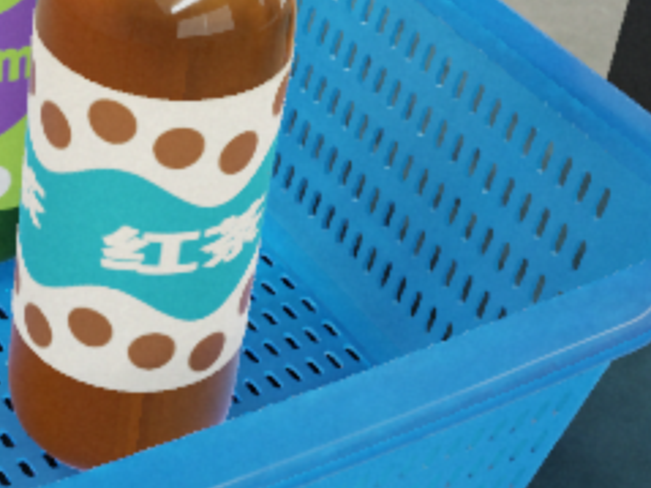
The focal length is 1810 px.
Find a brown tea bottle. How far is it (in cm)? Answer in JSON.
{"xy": [151, 42], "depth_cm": 41.8}
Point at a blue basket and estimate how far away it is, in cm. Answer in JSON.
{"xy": [488, 423], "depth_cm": 45.6}
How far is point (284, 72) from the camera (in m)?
0.442
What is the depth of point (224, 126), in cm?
43.2
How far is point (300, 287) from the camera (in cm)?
57.8
